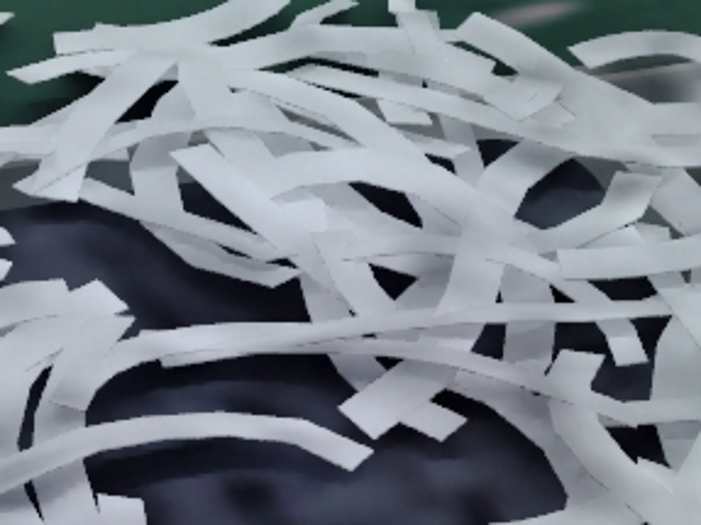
Work out how far the white curled strips @ x=240, y=142 is from the camera's viewpoint.
=> 0.341 m
What distance is the surface at x=438, y=81 from the camera at?
=> 0.353 m
How far off is the white curled strips @ x=240, y=142 from the surface at x=445, y=328?
=> 0.038 m
Report the depth value at the surface at x=594, y=374.
=> 0.311 m
Next, the distance between the surface at x=435, y=389 and the surface at x=594, y=374.
=> 0.015 m
i need the depth for the surface at x=435, y=389
=> 0.310 m
